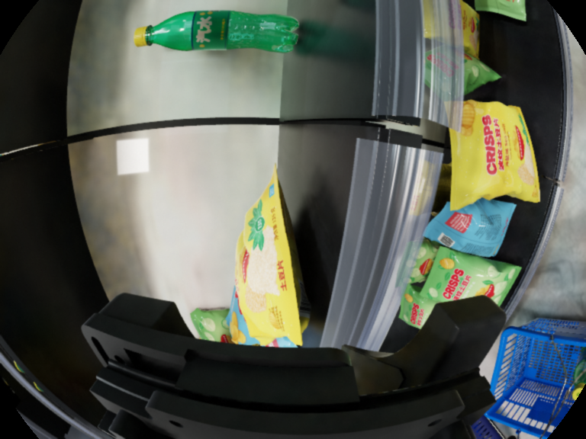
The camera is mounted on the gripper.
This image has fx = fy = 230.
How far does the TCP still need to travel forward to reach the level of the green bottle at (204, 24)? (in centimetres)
It's 15.6 centimetres.
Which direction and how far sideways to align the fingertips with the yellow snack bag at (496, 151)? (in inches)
About 12.6 inches to the right, I think.
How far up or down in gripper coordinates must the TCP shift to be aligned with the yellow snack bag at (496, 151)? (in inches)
It's 6.1 inches up.
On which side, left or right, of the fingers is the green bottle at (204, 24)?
Going by the photo, left.
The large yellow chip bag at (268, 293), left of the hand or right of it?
Left, as far as I can tell.
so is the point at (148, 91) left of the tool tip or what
Yes.
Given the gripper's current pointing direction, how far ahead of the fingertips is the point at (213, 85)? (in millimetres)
Approximately 258 millimetres.
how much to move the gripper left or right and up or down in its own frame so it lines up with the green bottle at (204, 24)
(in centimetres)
It's 12.2 centimetres to the left and 30.1 centimetres up.
